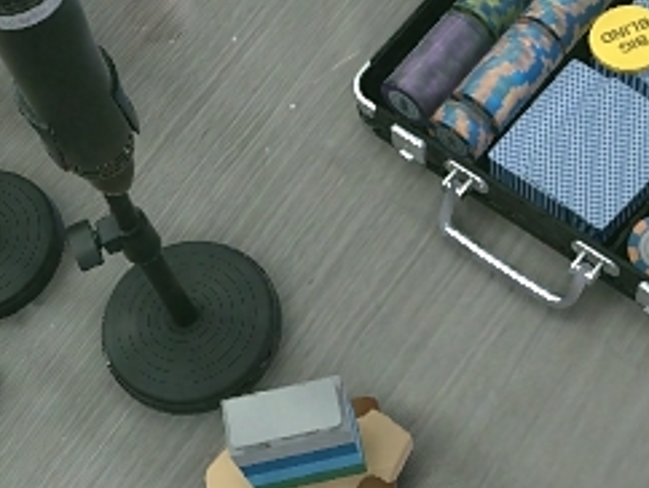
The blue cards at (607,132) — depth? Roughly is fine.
Its depth is about 79 centimetres.
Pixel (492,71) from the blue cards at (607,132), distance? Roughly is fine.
Just about 8 centimetres.
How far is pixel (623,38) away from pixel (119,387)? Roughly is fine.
Approximately 39 centimetres.
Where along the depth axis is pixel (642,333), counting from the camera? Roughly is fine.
Somewhere near 75 centimetres.
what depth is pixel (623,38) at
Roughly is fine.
Maybe 81 centimetres.
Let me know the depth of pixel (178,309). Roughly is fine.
75 centimetres from the camera.
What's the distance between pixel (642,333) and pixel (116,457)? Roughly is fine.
About 33 centimetres apart.
